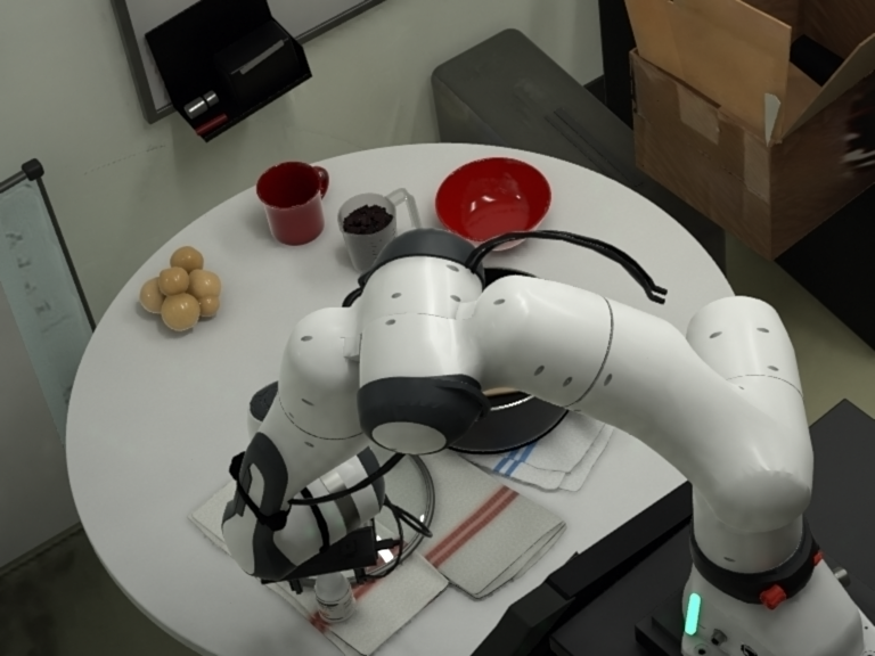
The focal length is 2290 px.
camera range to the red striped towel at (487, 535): 9.3ft.
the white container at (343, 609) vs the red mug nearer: The white container.
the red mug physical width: 0.3ft.
